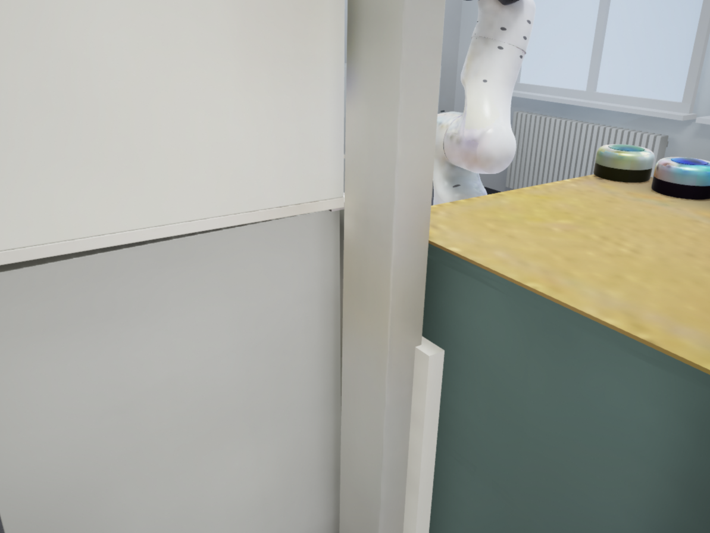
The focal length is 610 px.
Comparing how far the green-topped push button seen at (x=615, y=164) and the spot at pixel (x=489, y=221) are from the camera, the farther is the green-topped push button seen at (x=615, y=164).
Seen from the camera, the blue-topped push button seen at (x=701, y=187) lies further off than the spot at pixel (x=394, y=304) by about 15.8 cm.
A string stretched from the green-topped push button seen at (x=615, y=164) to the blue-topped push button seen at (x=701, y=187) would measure 10.8 cm.
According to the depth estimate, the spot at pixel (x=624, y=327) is 41.4 cm from the camera.
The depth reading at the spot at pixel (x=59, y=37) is 40.1 cm.
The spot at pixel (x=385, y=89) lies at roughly 48.6 cm from the camera.
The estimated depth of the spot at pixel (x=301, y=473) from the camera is 67.9 cm.
